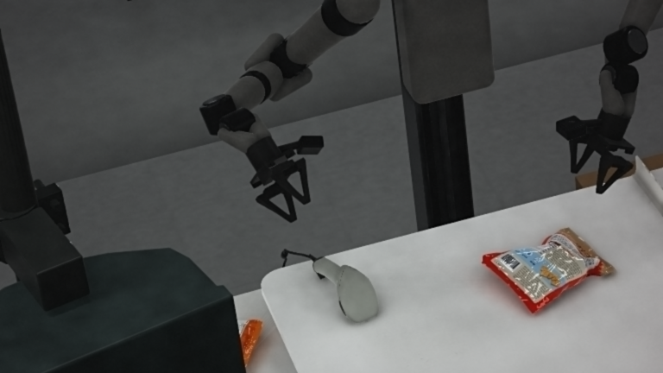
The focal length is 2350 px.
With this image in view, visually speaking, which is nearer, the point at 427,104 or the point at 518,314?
the point at 518,314

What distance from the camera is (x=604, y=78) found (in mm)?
4223

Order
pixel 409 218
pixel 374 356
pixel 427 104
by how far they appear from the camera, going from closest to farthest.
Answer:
1. pixel 374 356
2. pixel 427 104
3. pixel 409 218

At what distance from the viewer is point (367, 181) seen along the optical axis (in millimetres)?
5964

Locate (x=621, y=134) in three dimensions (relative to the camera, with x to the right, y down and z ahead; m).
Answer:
(0.524, -0.094, 4.241)

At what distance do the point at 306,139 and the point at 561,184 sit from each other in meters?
1.74

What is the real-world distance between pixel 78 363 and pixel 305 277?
6.634ft

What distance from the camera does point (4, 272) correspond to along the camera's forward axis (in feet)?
19.08

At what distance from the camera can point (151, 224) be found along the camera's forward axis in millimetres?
5914

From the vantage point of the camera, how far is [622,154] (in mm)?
5934

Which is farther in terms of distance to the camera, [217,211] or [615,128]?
[217,211]

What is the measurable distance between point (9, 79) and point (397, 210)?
135.73 inches

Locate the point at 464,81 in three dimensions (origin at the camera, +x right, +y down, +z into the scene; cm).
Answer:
(25.6, -20.3, 454.4)

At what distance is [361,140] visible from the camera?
612.5cm

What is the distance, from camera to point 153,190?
6.04m

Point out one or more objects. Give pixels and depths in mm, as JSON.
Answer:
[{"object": "table divider", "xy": [653, 192], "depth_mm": 4487}, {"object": "grey barcode scanner", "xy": [349, 287], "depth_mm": 4261}]

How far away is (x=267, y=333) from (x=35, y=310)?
1900 millimetres

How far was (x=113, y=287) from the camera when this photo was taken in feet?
8.17
